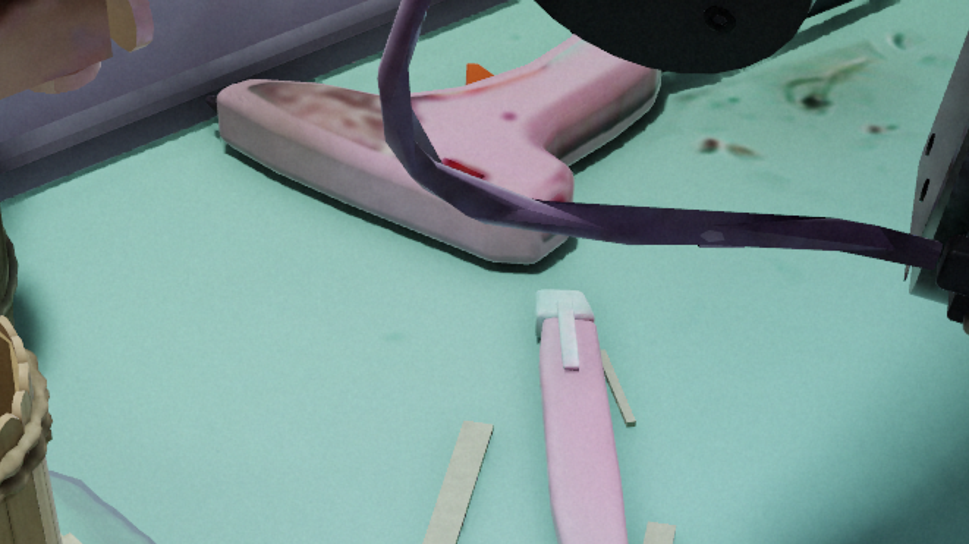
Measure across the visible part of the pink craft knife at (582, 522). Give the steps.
Physical size ≈ 1.9 cm
Endpoints: (554, 525), (625, 518)
Size in the image = √((625 − 554)² + (525 − 518)²) = 71 px
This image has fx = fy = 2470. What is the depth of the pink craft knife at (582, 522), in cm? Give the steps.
Distance = focal length × physical size ÷ size in the image = 2470 × 1.9 ÷ 71 = 66.1 cm
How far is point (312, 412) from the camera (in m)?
0.698
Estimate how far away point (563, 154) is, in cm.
76.0
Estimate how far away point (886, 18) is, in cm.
82.1
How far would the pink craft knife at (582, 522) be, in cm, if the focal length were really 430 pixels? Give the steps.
Distance = focal length × physical size ÷ size in the image = 430 × 1.9 ÷ 71 = 11.5 cm
